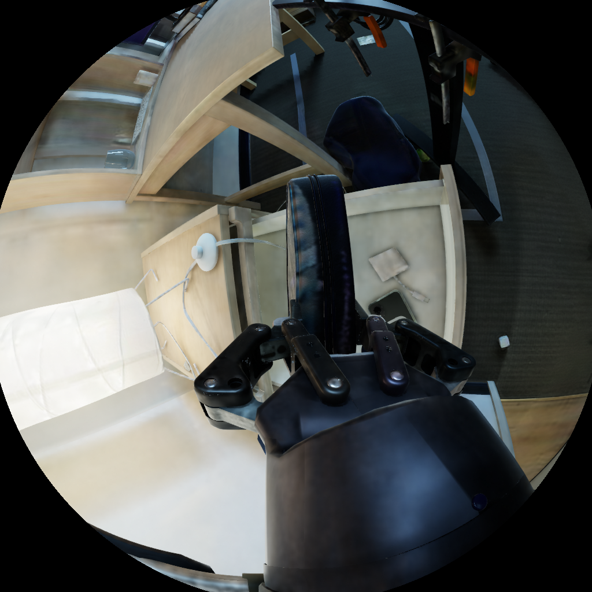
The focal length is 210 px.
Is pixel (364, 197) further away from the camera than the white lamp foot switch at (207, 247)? nope
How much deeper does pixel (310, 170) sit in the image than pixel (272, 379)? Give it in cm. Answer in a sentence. Along the optical axis, pixel (310, 170) is offset behind pixel (272, 379) by 26 cm.
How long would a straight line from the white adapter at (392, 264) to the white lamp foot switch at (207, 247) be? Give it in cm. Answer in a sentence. As the crow flies, the white adapter at (392, 264) to the white lamp foot switch at (207, 247) is 33 cm.
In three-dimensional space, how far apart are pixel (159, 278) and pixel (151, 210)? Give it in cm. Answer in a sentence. The real-world distance between pixel (159, 278) and pixel (151, 210) is approximately 44 cm.
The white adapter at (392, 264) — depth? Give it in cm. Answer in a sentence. The camera is separated from the white adapter at (392, 264) by 36 cm.
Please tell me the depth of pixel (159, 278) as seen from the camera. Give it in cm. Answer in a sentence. As far as I can tell, pixel (159, 278) is 54 cm from the camera.
